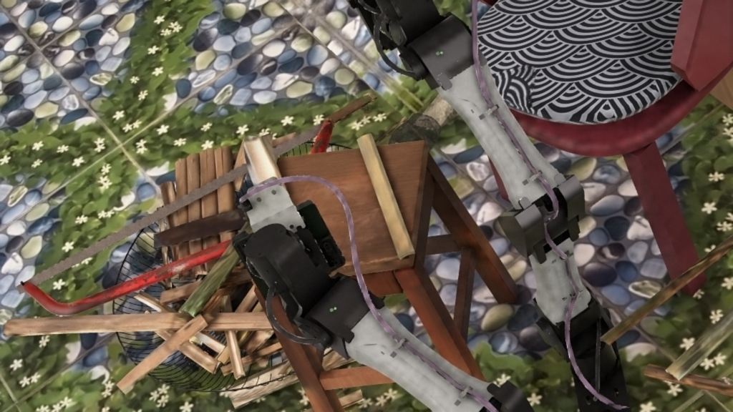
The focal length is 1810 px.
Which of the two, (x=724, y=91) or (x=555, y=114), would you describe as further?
(x=724, y=91)

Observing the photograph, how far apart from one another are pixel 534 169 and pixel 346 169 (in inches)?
14.39

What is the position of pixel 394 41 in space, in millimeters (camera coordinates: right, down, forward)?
(36, -207, 2284)

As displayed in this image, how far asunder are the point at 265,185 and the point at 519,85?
49.0 cm

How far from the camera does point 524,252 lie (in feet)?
7.434

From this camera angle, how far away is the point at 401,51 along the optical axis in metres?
2.210

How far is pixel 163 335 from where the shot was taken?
2.871 meters

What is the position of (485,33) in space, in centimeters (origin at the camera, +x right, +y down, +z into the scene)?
(17.0, -24.6, 258.3)

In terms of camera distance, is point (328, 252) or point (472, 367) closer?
point (328, 252)

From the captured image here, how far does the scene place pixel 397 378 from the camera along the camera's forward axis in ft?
6.765

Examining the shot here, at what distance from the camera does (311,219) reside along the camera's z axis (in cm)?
224.1

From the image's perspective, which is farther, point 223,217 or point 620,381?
point 223,217

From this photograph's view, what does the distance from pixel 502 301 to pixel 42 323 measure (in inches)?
30.32

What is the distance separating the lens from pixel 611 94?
238.5 cm

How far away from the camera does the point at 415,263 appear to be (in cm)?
233.3

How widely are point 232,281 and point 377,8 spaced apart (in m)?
0.707

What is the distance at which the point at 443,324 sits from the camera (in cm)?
239.2

